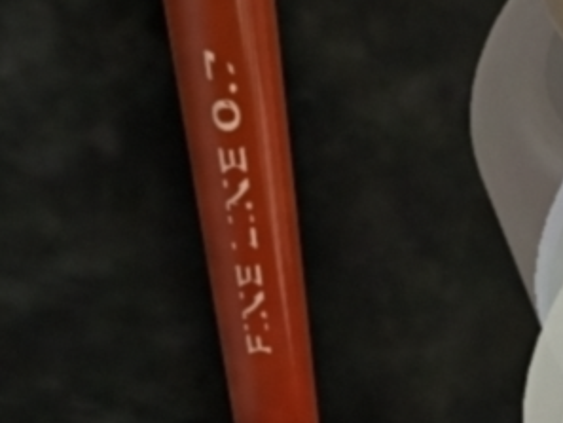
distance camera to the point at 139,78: 132 mm
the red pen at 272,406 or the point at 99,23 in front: the point at 99,23
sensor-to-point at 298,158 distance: 142 mm
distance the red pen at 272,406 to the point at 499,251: 39 mm
